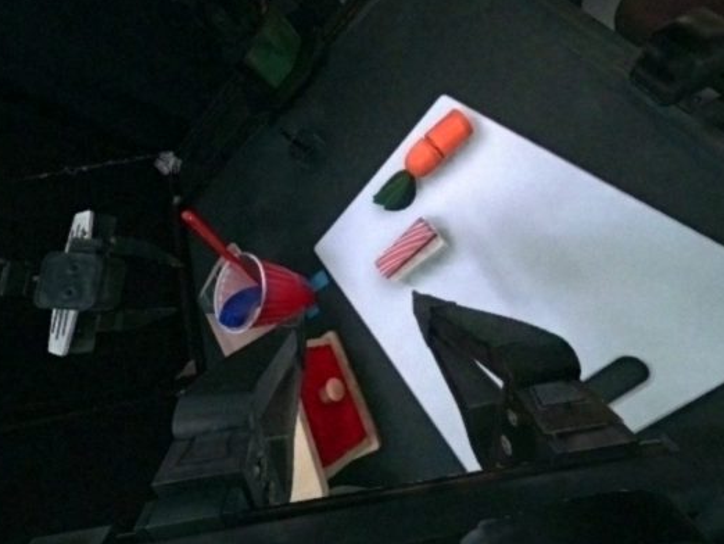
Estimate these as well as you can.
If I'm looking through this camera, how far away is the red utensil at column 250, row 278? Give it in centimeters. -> About 34.6 cm.
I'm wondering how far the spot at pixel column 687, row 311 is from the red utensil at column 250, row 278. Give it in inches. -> Best guess: 16.3 in.
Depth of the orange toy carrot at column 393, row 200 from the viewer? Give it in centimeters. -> About 33.5 cm from the camera.
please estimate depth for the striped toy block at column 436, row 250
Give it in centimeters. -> About 29.2 cm.
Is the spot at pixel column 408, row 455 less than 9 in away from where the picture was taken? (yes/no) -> No
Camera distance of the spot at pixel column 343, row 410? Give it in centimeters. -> That's 31.9 cm.
